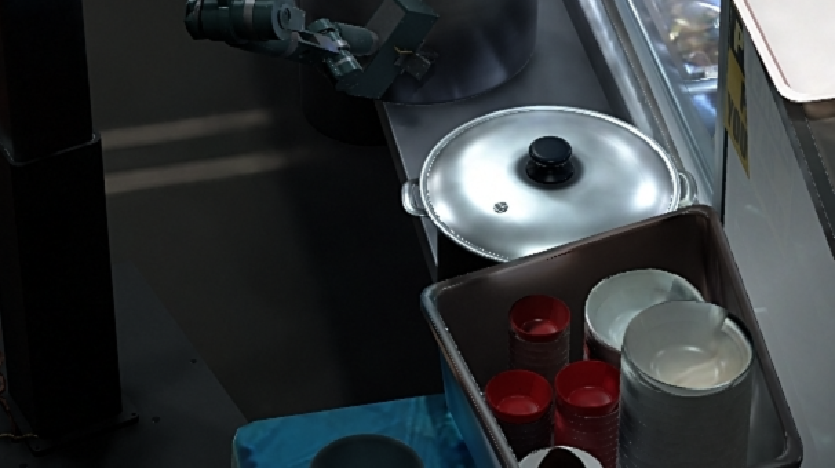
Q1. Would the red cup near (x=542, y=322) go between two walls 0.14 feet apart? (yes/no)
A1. no

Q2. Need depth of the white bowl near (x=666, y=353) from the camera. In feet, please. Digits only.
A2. 12.7

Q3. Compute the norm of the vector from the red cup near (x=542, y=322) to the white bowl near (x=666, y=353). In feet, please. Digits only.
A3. 0.8

